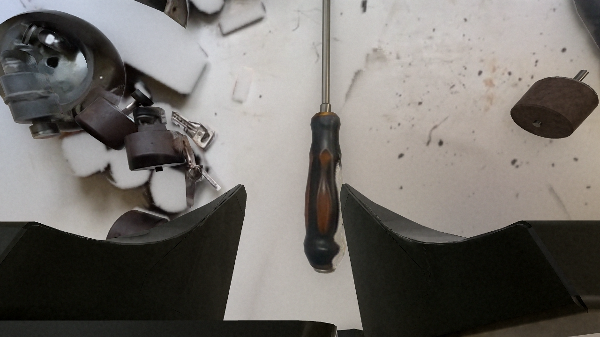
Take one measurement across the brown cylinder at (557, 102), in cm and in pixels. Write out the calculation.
Real span ≈ 3.8 cm
Edge pixels: (535, 82), (580, 123)
Apparent span = √((580 − 535)² + (123 − 82)²) = 61 px
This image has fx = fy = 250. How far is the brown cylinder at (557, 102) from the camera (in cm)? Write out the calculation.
Distance from the camera = focal length × real span ÷ apparent span = 250 × 3.8 ÷ 61 = 15.6 cm
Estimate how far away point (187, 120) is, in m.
0.208
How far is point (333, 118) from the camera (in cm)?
18.2
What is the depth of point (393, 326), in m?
0.075
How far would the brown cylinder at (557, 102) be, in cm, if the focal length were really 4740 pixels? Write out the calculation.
Distance from the camera = focal length × real span ÷ apparent span = 4740 × 3.8 ÷ 61 = 295.3 cm
